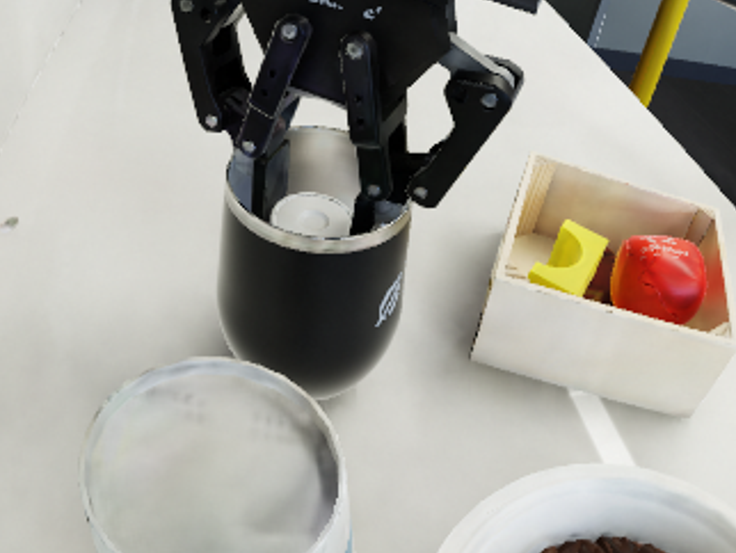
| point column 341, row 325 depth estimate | 27.8 cm |
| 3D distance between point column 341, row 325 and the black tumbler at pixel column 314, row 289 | 2.4 cm |
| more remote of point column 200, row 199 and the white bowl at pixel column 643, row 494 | Point column 200, row 199 |
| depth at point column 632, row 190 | 40.4 cm |
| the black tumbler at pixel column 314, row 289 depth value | 26.2 cm |
